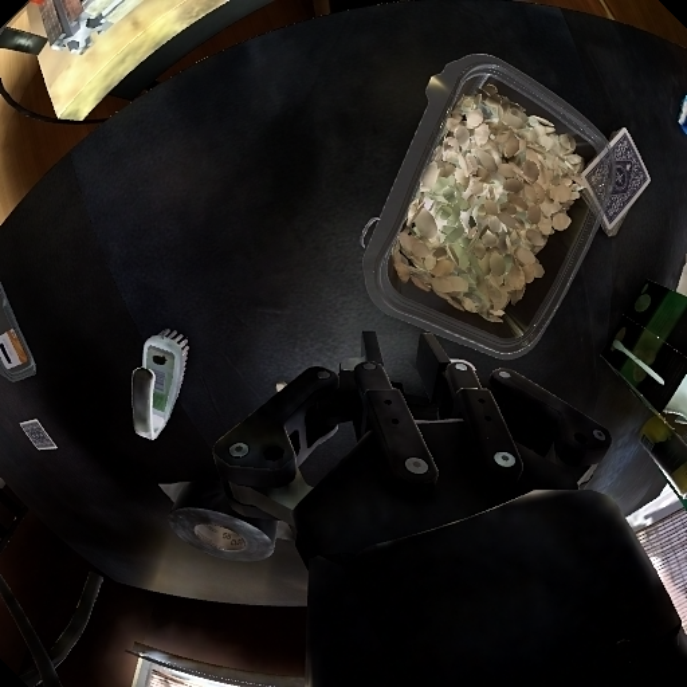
### The green bottle box seen at [663, 354], left of the hand or right of it? Use a full sentence.
Measured against the claw, the green bottle box seen at [663, 354] lies right.

### Report the distance the green bottle box seen at [663, 354] lies ahead of the fingertips along the gripper's heading. Use a full sentence.
The approach depth from the fingertips to the green bottle box seen at [663, 354] is about 1.7 cm.

### What is the lateral distance, with direction, from the gripper tips to the white scrubbing brush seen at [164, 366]? Use a full sentence.
The left/right displacement of the white scrubbing brush relative to the tool tip is 19.1 cm left.

### TCP to the spot at pixel [256, 529], side/vertical/depth components? Use a full sentence.
Measured from the fingertips in the gripper frame, the spot at pixel [256, 529] lies 13.5 cm left, 28.1 cm down and 5.8 cm forward.

